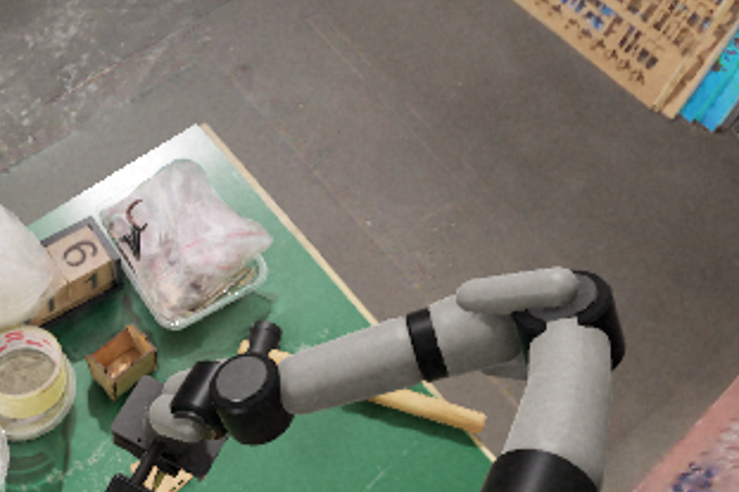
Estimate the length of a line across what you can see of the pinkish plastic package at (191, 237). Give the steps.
Physical size: about 16.1 cm
Edges: (152, 173), (223, 291)
Apparent size = sqrt((223 - 152)^2 + (291 - 173)^2) = 138 px
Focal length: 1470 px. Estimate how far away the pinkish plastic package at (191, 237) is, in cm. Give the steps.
Distance = focal length * physical size / apparent size = 1470 * 16.1 / 138 = 171.5 cm
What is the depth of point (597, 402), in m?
1.140
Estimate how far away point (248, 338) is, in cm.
165.8
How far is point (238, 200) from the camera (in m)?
1.783
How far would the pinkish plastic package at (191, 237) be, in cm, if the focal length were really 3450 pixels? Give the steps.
Distance = focal length * physical size / apparent size = 3450 * 16.1 / 138 = 402.5 cm
